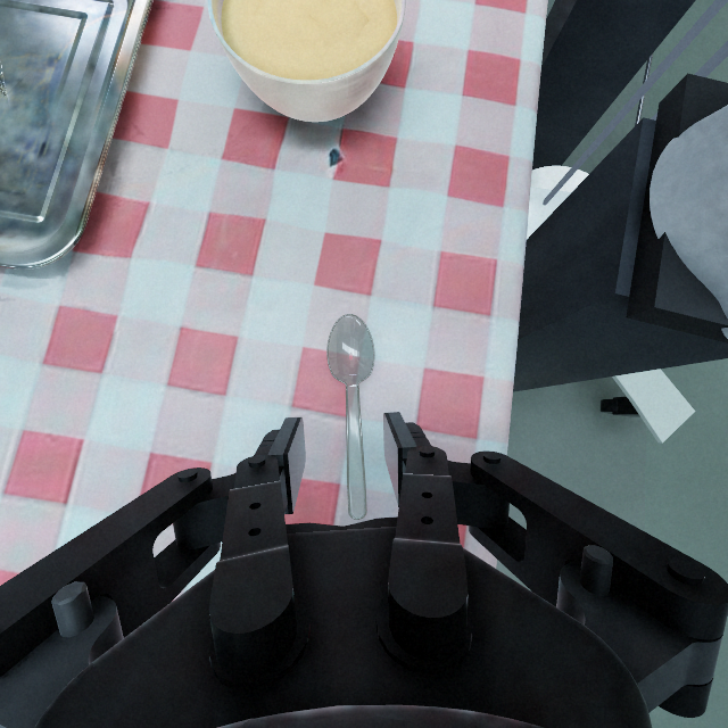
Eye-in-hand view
The grey spoon at x=361, y=345 — how much sideways and how much up or down to line up? Reply in plain English. Move 1.1 centimetres to the right and 2.5 centimetres up.
whats the distance to the bowl at x=344, y=88 from the gripper fingers
Reply in plain English. Distance is 20.1 centimetres.
Is the gripper going to be short of the grey spoon at x=361, y=345 even after moving 22 centimetres in the direction it points? no
Does the spot at pixel x=18, y=170 sit on the left-hand side of the gripper in this picture? yes
the 3d offset from hand to the spot at pixel x=704, y=238 in hand frame
Reply in plain English. Move 21.2 centimetres to the right, 9.0 centimetres up and 7.0 centimetres forward.
How much approach distance remains between the fingertips and the spot at pixel x=18, y=170? Reply in plain English. Approx. 14.3 centimetres.
